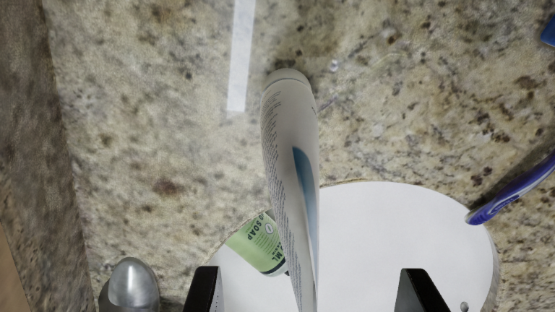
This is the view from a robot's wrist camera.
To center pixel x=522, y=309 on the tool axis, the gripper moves twenty-seven centimetres right and twenty-three centimetres down.
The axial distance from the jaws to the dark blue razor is sixteen centimetres.
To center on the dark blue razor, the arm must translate right.
